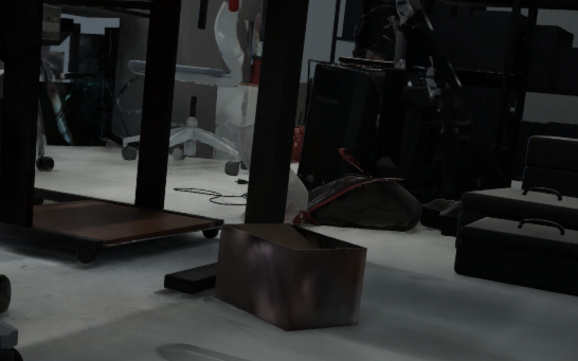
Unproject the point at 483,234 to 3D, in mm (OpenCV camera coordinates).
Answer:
(457, 128, 2061)

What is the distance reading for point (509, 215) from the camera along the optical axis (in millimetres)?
2357

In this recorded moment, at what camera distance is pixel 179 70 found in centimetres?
382.4

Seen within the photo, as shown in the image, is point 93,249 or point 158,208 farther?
point 158,208

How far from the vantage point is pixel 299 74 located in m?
1.86

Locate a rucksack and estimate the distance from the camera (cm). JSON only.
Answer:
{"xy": [360, 199], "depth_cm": 268.6}

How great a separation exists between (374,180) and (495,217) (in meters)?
0.47

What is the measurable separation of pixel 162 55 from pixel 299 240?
836 mm

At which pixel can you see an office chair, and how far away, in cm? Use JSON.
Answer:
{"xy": [221, 30], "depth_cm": 376.1}

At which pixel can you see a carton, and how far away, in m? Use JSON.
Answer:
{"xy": [289, 298], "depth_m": 1.431}

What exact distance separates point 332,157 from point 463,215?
74.4 centimetres

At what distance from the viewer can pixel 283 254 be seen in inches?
57.05

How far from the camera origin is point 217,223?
2.20 m

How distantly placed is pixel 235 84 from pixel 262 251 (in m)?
2.36

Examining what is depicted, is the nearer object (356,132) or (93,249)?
(93,249)

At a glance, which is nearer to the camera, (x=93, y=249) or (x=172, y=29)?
(x=93, y=249)

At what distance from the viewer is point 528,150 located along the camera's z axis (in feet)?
9.68

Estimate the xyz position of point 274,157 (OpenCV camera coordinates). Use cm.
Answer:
(-3.0, -4.8, 181.0)

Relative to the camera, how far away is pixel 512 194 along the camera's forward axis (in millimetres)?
2503

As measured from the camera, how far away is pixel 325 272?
4.809 feet
